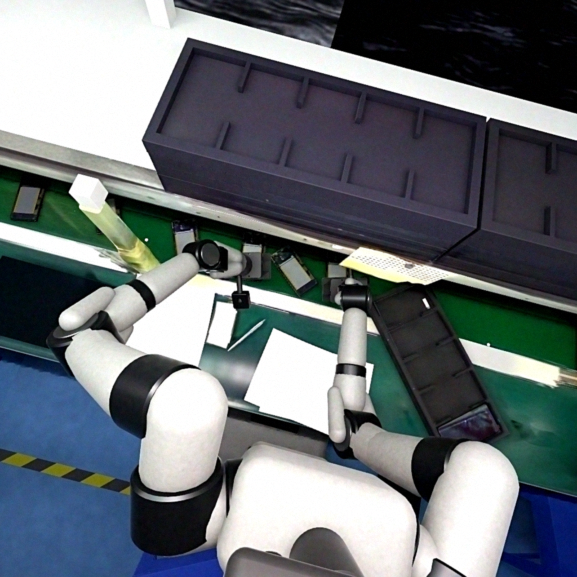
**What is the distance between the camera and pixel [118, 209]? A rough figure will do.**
roughly 1.09 m

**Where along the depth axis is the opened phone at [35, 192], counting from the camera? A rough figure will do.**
roughly 1.08 m

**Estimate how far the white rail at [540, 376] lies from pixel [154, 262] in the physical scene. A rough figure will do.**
roughly 1.16 m

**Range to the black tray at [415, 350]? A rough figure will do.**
roughly 1.01 m

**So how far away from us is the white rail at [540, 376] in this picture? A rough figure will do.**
roughly 1.04 m

